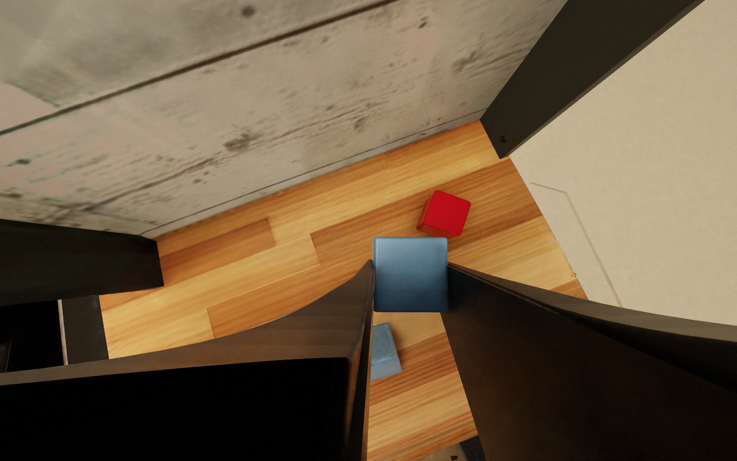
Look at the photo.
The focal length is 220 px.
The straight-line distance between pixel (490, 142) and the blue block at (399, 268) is 187 millimetres.
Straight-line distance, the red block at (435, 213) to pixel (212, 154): 150 millimetres.
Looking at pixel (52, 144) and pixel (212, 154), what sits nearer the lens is pixel (52, 144).
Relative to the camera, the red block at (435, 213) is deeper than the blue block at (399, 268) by 81 millimetres.
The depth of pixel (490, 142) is 204 millimetres.
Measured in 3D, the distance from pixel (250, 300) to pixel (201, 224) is 84 millimetres.
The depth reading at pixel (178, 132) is 106 millimetres.
